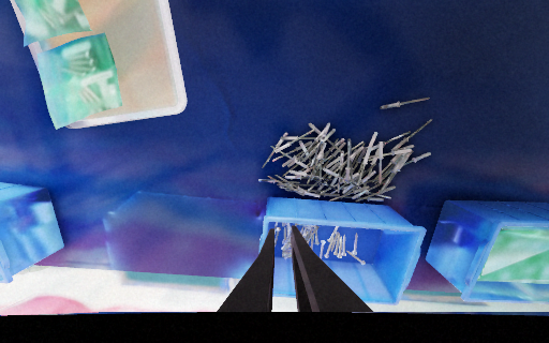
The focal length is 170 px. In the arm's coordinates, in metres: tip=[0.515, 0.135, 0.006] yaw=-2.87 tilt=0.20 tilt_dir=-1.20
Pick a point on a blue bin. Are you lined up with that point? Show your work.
Blue bin: at (455, 235)
Going straight down, the gripper lands at: (280, 192)
Offset right in the picture ≈ 0.189 m
Offset up in the picture ≈ -0.039 m
Picture right, in the arm's axes = (cos(yaw), sin(yaw)) = (cos(-2.87), sin(-2.87)) = (-0.963, -0.268)
Picture up, in the arm's axes = (-sin(yaw), cos(yaw)) = (0.268, -0.963)
Move = offset right * picture right + offset up * picture up = 0.189 * (-0.963, -0.268) + (-0.039) * (0.268, -0.963) = (-0.192, -0.013) m
Target = tip + move = (0.515, 0.135) + (-0.192, -0.013) = (0.323, 0.122) m
Length of the move = sqrt((-0.192)^2 + (-0.013)^2) = 0.192 m
Lined up (within 0.02 m)? 0.192 >= 0.02, so no
